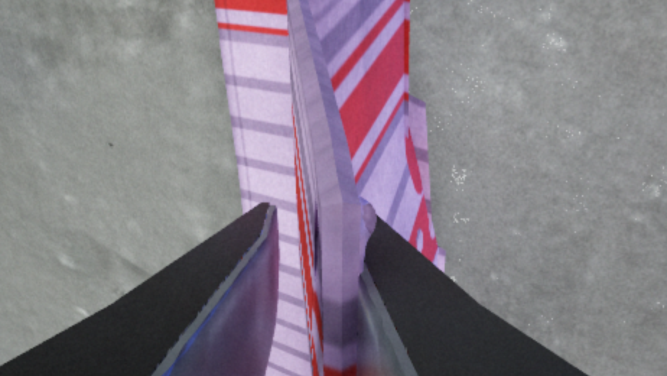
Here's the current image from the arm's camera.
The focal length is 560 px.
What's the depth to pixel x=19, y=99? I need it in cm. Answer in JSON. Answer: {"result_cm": 41.4}
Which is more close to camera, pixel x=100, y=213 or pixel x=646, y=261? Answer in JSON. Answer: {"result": "pixel x=646, y=261"}
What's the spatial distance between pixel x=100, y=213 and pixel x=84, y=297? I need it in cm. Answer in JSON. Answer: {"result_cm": 12.1}
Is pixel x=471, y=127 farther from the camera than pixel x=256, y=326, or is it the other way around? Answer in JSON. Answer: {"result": "pixel x=471, y=127"}
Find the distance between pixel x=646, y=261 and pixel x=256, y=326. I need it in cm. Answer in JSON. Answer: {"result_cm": 25.2}
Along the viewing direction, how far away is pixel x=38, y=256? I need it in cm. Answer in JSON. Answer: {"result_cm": 52.0}
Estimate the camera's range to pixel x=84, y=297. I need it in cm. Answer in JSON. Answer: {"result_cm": 52.0}
